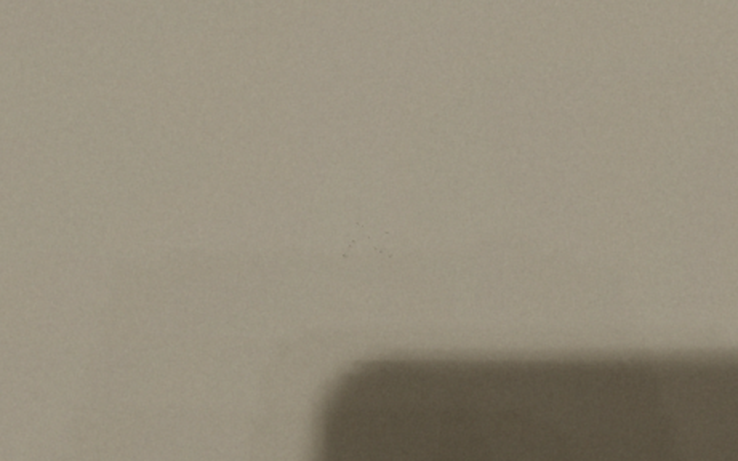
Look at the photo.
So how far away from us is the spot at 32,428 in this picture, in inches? 1.1 inches.
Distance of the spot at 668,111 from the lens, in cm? 4.4 centimeters.
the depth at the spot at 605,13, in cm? 5.1 centimeters.
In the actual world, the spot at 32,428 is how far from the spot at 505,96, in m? 0.034 meters.
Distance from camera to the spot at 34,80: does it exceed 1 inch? Yes.
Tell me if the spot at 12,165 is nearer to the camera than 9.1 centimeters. Yes.
